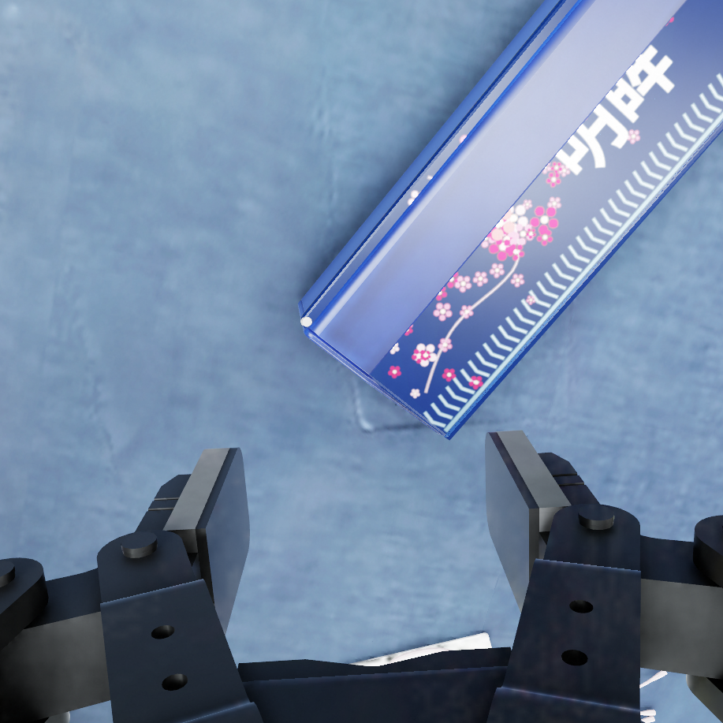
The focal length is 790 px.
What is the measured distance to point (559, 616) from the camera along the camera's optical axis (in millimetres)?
83

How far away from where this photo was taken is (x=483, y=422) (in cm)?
26.3

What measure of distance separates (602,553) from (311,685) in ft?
0.143

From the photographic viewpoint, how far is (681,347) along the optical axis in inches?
10.40

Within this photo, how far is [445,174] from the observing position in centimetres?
20.1

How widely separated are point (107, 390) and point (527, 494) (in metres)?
0.158

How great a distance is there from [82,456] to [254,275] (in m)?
0.080

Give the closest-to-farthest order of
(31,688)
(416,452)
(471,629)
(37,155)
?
(31,688) < (37,155) < (416,452) < (471,629)

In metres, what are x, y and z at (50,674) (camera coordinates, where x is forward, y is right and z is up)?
(0.107, -0.042, -0.042)

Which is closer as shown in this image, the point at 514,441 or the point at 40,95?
the point at 514,441

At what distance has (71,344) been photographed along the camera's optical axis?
0.238m

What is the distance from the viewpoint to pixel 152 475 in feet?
0.833

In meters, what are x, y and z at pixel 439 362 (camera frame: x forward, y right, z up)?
(0.214, 0.021, 0.000)

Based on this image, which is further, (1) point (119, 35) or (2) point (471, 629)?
(2) point (471, 629)

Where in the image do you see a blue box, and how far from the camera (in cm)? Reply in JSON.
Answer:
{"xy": [556, 136], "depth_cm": 20.1}

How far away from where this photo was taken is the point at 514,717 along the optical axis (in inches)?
2.59

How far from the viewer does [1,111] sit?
0.709 feet

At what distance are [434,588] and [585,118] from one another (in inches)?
6.53
